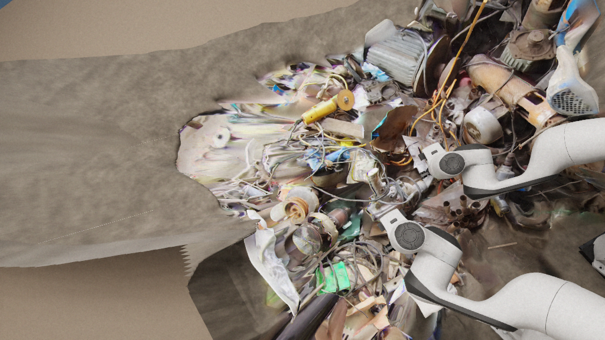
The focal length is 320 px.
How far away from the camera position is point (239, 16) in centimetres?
243.6

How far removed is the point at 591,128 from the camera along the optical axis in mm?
746

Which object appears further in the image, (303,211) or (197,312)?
(197,312)

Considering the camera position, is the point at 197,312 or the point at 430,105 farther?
the point at 197,312

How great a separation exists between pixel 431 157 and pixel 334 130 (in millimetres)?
524

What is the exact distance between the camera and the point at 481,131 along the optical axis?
122.0cm

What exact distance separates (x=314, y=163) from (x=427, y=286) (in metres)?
0.76

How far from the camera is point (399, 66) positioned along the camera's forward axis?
4.712ft

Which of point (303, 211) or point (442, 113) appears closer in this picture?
point (303, 211)

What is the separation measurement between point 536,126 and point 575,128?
0.40 m

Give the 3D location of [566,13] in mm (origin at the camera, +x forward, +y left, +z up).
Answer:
(1106, -926, 547)

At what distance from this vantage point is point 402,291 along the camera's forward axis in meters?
1.03

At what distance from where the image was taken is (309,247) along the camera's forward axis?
1.21 m

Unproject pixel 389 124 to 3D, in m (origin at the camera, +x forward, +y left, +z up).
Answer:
(1.347, -0.372, 0.195)

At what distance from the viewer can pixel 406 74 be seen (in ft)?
4.70

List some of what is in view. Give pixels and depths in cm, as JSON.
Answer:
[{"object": "grey finned electric motor", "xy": [399, 46], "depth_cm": 140.6}, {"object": "curved brown sheet", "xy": [386, 129], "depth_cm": 136.5}, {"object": "white plastic bag", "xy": [260, 251], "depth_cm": 125.4}, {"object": "wooden board", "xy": [348, 130], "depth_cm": 148.6}]

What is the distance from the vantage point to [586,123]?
2.503ft

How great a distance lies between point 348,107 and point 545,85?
2.552 ft
